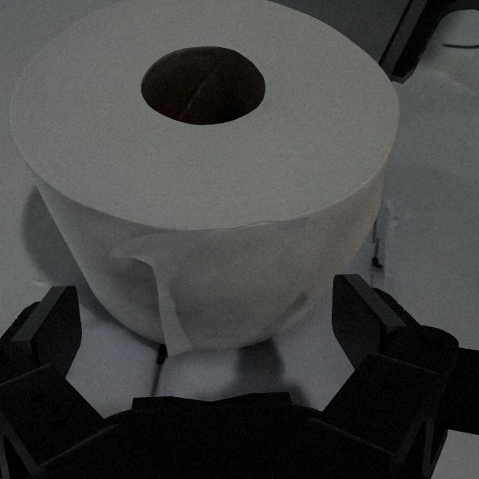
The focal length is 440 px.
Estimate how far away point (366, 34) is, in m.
0.347
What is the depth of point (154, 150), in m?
0.140
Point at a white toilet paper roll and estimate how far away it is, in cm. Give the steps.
Position in the image: (132, 110)
Endpoints: (64, 238), (381, 68)
Apparent size = sqrt((381 - 64)^2 + (238 - 68)^2) = 360 px
Real size: about 12.9 cm
Depth = focal length * real size / apparent size = 440 * 12.9 / 360 = 15.8 cm
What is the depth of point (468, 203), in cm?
25.2
